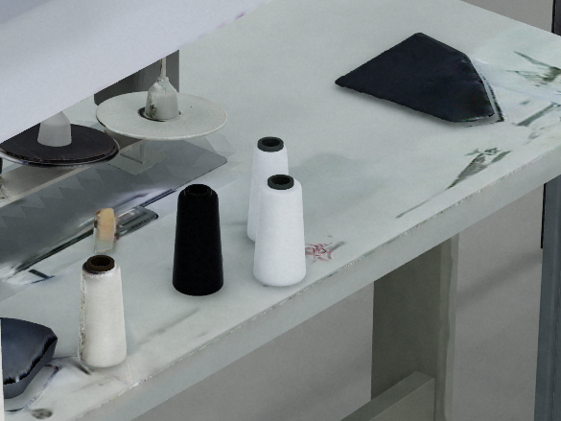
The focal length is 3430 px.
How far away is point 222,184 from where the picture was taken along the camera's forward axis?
12.571ft

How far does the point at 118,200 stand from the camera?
149.18 inches

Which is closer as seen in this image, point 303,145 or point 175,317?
point 175,317

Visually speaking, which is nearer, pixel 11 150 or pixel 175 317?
pixel 11 150

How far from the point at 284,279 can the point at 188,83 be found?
502mm

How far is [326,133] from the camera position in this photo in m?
3.946

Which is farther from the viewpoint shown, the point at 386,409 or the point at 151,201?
the point at 386,409

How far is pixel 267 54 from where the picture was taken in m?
4.132

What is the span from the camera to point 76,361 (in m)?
3.487

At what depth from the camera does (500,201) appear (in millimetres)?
3866

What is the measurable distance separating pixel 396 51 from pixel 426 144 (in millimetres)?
229

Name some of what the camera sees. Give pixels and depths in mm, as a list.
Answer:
- black thread cone [201, 219]: 3568 mm
- white thread cone [283, 218]: 3592 mm
- thread stand [46, 142]: 3254 mm
- small tan block [104, 222]: 3731 mm

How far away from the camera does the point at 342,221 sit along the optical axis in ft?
12.332

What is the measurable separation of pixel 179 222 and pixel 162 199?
0.724 ft

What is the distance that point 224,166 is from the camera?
3871 mm

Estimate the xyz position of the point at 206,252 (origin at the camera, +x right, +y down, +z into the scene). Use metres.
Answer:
(-0.077, 0.044, 3.585)

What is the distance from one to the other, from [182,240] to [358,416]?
2.364 ft

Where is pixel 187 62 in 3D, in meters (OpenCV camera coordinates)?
(-0.111, -0.177, 4.108)
